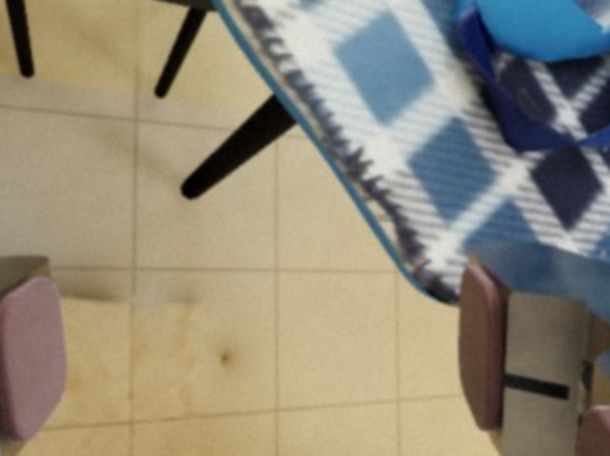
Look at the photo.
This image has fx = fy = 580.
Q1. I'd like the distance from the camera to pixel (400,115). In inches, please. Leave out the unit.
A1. 13.0

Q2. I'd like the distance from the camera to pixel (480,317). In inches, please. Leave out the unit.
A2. 4.4

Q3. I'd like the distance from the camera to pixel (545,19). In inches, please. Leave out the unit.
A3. 13.6

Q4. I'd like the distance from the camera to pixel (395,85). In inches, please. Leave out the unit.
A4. 13.1

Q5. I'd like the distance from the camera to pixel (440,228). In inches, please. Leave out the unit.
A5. 13.1

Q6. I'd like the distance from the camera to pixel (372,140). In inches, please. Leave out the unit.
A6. 12.7

